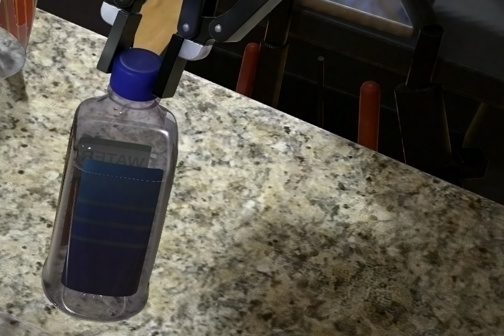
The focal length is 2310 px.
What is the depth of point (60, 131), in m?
1.789
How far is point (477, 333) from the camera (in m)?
1.674
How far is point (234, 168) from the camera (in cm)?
178.6
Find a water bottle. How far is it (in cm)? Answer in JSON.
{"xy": [104, 280], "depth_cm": 138.0}
